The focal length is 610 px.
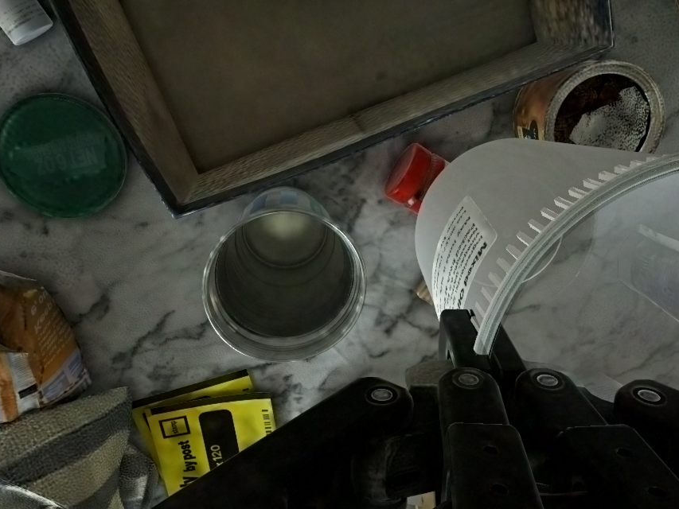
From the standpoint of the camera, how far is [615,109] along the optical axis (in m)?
0.44

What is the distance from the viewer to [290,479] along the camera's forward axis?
0.09 m

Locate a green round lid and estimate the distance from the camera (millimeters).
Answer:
[60,167], 441 millimeters

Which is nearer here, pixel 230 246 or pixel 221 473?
pixel 221 473

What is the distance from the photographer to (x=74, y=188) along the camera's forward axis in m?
0.45

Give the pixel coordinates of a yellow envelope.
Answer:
[230,386]

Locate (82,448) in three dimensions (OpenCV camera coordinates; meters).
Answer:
(-0.191, 0.144, 0.463)

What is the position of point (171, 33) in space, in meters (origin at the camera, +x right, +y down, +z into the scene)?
(-0.114, -0.150, 0.422)

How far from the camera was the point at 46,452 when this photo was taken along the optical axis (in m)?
0.45

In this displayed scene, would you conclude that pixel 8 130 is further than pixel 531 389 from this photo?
Yes

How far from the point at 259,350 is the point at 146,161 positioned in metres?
0.13

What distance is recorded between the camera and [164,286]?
1.590 feet

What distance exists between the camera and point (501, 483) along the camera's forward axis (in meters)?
0.09

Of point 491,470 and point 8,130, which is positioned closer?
point 491,470

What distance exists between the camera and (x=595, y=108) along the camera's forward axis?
0.46 m

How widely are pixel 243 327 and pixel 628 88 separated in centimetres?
31.1

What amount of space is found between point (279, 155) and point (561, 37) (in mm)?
203

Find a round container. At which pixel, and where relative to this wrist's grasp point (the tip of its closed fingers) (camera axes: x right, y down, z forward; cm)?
(280, 313), offset (-7.4, 1.7, 25.0)

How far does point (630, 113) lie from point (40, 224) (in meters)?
0.44

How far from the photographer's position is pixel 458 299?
0.18m
